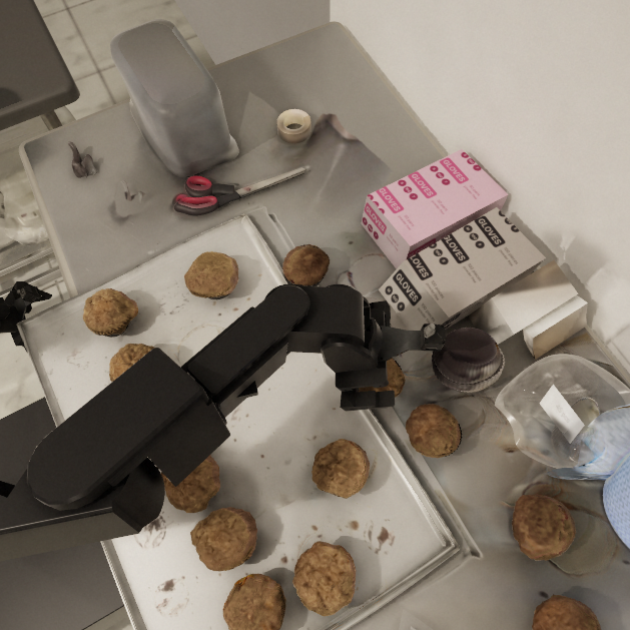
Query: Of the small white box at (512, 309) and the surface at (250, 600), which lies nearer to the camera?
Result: Of the two, the small white box at (512, 309) and the surface at (250, 600), the one nearest the camera is the surface at (250, 600).
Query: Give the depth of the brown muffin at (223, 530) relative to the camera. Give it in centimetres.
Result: The depth of the brown muffin at (223, 530) is 68.3 cm.
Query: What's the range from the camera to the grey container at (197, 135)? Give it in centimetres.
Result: The grey container at (197, 135) has a depth from the camera of 90.9 cm.
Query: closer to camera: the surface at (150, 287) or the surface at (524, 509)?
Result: In this photo, of the surface at (150, 287) and the surface at (524, 509), the one closer to the camera is the surface at (524, 509).
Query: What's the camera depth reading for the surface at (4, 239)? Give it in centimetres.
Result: Along the camera's viewing axis, the surface at (4, 239) is 167.8 cm out.
